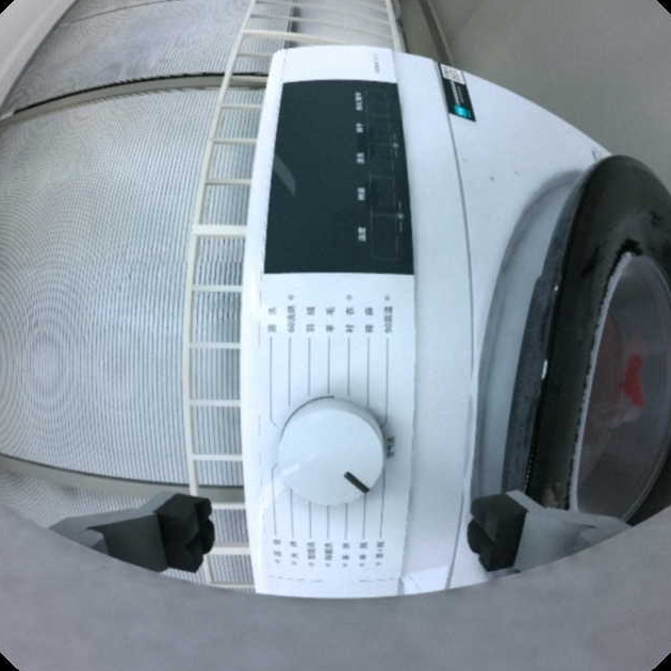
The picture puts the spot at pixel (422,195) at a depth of 180 mm.
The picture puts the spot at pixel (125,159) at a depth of 1174 mm.
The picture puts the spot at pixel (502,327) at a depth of 200 mm.
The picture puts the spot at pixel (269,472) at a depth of 168 mm.
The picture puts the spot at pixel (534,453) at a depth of 134 mm.
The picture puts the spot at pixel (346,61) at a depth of 183 mm.
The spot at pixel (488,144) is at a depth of 193 mm.
